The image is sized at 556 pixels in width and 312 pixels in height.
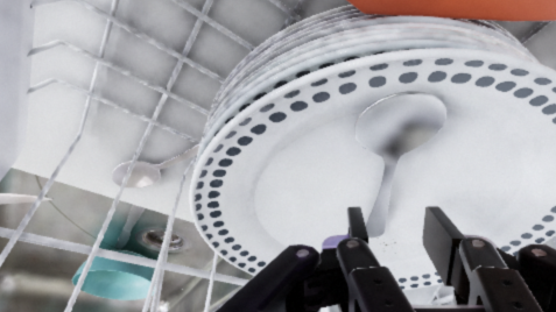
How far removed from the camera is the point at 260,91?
0.554ft

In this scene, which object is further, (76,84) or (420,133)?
(76,84)

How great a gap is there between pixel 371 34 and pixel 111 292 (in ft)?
2.952

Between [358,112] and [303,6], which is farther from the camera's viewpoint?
[303,6]

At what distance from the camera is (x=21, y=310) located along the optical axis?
0.859 meters

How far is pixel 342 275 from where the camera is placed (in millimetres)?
111

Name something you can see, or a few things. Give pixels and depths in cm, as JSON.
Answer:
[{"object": "plate", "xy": [375, 39], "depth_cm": 14.9}, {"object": "utensil", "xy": [400, 123], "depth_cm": 17.0}, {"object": "steel spoon", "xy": [142, 174], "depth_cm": 34.1}]

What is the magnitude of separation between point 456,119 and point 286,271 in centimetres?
12.6

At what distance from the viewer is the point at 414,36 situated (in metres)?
0.146

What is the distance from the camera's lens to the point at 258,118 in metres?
0.159

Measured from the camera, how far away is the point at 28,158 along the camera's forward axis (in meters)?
0.338

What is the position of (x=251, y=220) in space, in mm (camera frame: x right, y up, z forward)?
(-17, -49, 244)

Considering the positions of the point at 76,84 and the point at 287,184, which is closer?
the point at 287,184

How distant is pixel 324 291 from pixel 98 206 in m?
0.646

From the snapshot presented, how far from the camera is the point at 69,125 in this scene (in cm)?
30.2

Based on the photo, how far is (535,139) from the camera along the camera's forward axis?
0.163 m

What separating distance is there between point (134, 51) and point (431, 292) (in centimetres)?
35.9

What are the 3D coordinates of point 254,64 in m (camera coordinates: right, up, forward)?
(-0.010, 0.050, 0.189)
